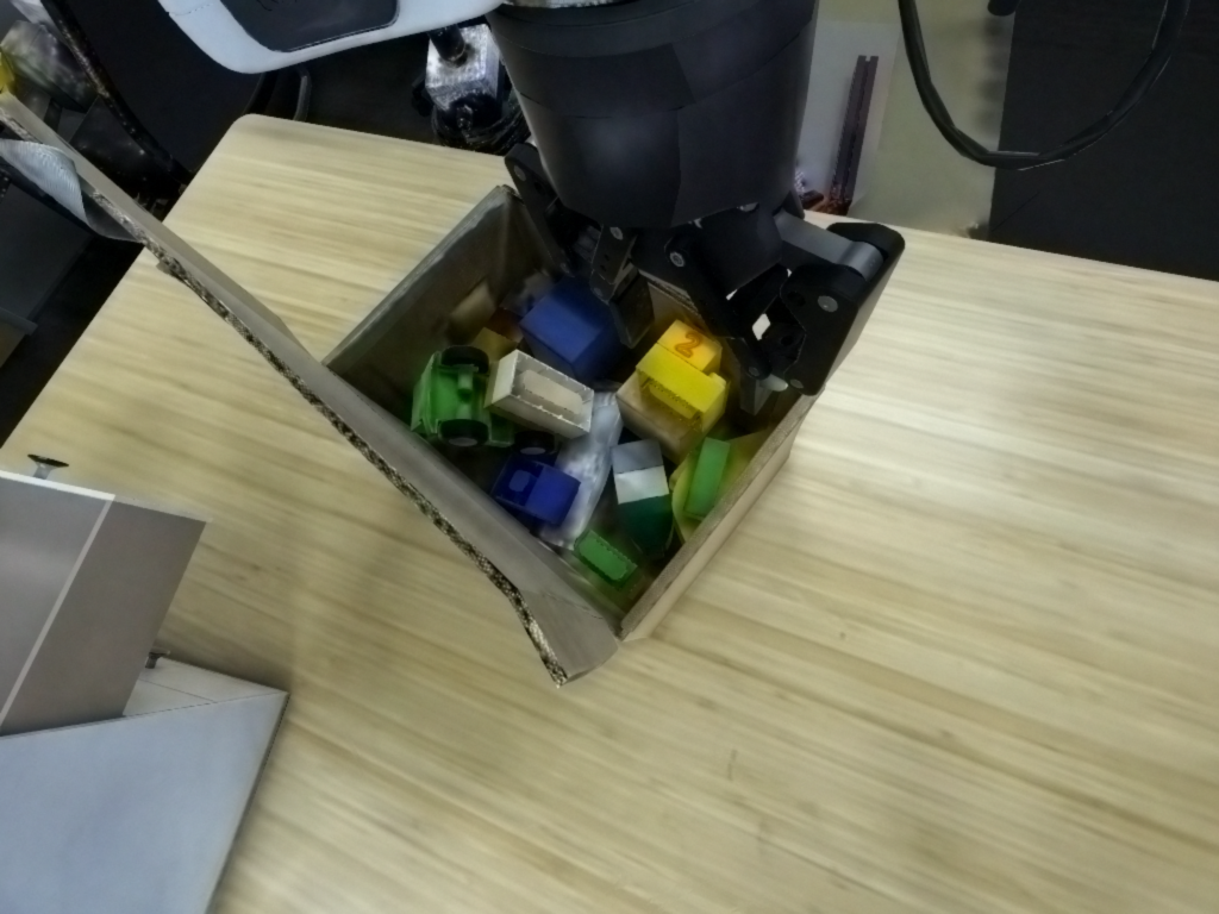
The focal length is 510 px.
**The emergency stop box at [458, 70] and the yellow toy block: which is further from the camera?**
The emergency stop box.

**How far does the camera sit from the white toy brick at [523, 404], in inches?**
Approx. 12.2 inches.

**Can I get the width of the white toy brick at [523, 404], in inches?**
Approx. 1.6 inches.

